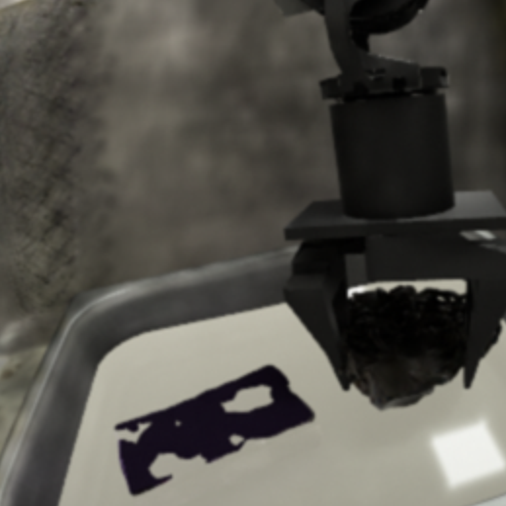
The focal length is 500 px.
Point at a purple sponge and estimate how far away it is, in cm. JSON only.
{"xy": [284, 415], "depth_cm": 27.5}
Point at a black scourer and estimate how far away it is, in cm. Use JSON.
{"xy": [393, 348], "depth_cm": 25.6}
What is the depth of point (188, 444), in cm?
27.0
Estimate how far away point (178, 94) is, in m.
0.389
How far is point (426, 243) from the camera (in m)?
0.211
